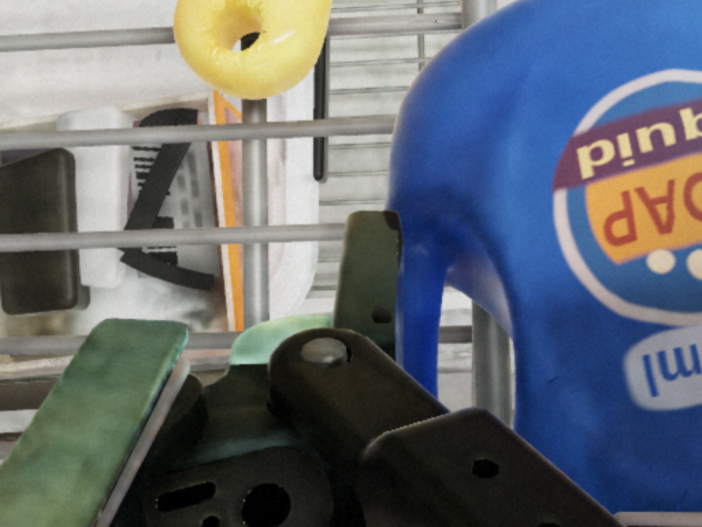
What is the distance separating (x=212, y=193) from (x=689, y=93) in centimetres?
47.2

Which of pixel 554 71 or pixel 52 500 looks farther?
pixel 554 71

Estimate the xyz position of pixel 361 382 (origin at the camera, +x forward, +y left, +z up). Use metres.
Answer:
(0.115, -0.001, -0.012)

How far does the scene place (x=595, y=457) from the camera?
0.133m

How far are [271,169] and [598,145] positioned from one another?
51.3 cm

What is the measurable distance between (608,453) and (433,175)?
0.150 ft

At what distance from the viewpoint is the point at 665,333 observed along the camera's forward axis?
135 millimetres

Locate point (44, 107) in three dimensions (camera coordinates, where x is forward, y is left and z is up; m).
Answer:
(0.669, 0.178, 0.090)

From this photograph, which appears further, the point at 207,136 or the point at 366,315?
the point at 207,136

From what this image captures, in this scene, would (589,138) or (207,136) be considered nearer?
(589,138)

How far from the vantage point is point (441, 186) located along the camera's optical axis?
0.514 ft

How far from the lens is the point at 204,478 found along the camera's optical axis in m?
0.116

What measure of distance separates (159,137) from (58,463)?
0.134m

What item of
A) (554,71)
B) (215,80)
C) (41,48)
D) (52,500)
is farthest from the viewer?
(41,48)

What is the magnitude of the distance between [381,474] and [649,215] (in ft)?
0.193

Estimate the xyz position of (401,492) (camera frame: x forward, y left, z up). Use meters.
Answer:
(0.096, -0.004, -0.019)

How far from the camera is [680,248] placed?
0.453ft

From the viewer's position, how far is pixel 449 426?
0.100 m

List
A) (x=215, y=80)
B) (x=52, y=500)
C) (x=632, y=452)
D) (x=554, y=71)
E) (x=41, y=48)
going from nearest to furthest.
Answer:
(x=52, y=500) < (x=632, y=452) < (x=554, y=71) < (x=215, y=80) < (x=41, y=48)

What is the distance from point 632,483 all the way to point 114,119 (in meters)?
0.505

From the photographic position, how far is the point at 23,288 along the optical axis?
58.9 cm

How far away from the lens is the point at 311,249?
2.102 ft

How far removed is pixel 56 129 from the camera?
0.604m
